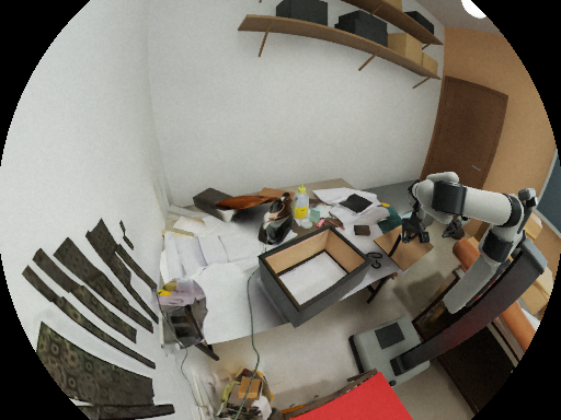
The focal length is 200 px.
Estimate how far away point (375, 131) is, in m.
1.767
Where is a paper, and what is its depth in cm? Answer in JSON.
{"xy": [339, 196], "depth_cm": 131.2}
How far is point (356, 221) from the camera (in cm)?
110.2
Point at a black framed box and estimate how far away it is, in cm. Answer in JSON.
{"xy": [313, 246], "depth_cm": 87.0}
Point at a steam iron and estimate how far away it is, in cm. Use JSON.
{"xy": [283, 224], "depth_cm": 99.5}
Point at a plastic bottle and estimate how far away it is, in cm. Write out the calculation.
Pixel: (298, 213)
Edges: (300, 193), (300, 218)
Apparent span = 218 - 193 = 25 px
Actual span ≈ 14.7 cm
Distance from the camera = focal length × actual span / apparent span = 200 × 14.7 / 25 = 117.6 cm
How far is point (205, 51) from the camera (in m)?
0.910
